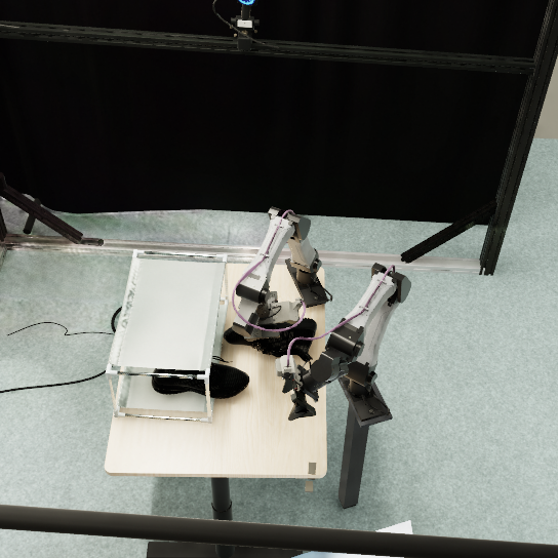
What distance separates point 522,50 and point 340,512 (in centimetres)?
180.6

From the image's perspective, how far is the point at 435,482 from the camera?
3.138 m

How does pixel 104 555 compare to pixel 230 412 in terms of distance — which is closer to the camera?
pixel 230 412

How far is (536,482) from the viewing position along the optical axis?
3.142 meters

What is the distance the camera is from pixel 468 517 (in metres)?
3.045

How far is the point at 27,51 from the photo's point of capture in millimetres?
3462

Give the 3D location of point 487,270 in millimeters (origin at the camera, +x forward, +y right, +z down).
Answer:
(3810, 886, -38)

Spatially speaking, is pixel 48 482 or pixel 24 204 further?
pixel 24 204

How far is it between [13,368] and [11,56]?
1.135 metres

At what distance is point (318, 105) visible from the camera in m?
3.612

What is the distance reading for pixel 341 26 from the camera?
10.914ft

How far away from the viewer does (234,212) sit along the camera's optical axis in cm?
405.7

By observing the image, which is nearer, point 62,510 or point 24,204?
point 62,510

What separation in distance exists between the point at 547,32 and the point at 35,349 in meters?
2.162

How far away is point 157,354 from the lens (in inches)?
97.73

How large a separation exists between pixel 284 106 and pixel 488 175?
0.911m

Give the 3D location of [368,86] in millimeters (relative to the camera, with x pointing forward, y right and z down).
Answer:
(3512, 346, -731)

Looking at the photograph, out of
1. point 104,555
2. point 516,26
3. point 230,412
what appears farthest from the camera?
point 516,26

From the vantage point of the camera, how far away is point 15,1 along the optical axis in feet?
10.880

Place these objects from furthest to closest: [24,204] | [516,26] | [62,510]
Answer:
[24,204] → [516,26] → [62,510]

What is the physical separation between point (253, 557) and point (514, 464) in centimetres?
100.7

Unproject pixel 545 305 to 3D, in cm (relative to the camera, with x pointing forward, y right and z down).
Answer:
(372.5, 111.3, 10.7)

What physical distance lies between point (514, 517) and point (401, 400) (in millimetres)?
610
